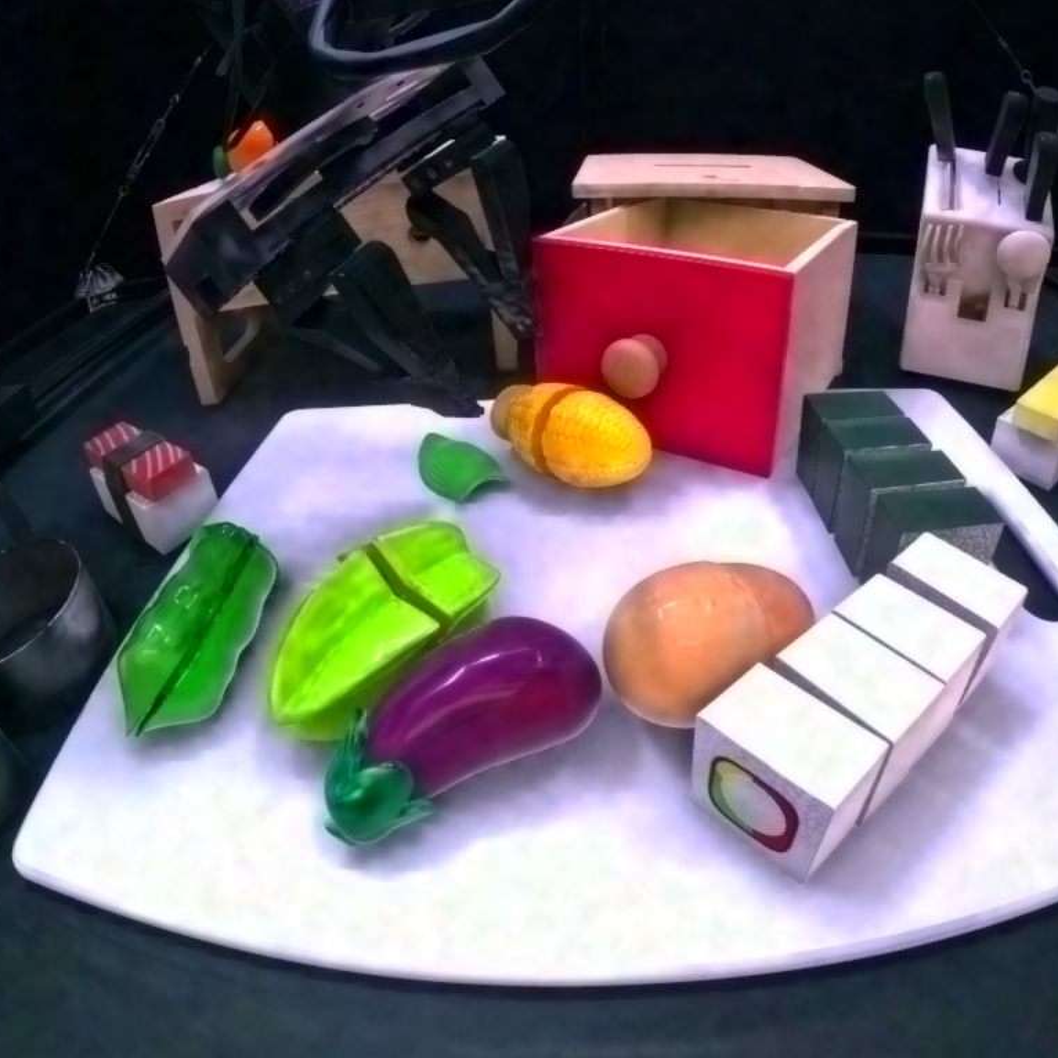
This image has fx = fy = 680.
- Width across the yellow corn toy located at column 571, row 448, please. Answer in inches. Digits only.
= 1.6
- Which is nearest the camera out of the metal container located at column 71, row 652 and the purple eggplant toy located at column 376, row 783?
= purple eggplant toy
